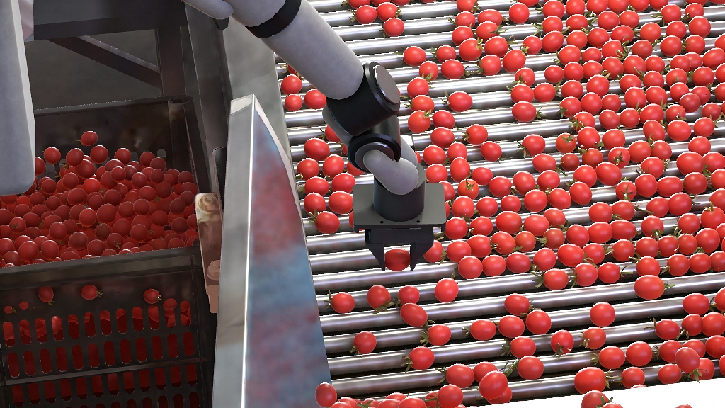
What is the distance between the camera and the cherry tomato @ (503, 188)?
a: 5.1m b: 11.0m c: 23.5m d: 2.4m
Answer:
d: 2.4m
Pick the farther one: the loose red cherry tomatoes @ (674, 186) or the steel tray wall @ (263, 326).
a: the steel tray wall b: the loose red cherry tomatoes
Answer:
b: the loose red cherry tomatoes
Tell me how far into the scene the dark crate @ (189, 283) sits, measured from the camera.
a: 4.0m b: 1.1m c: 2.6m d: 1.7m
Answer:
c: 2.6m
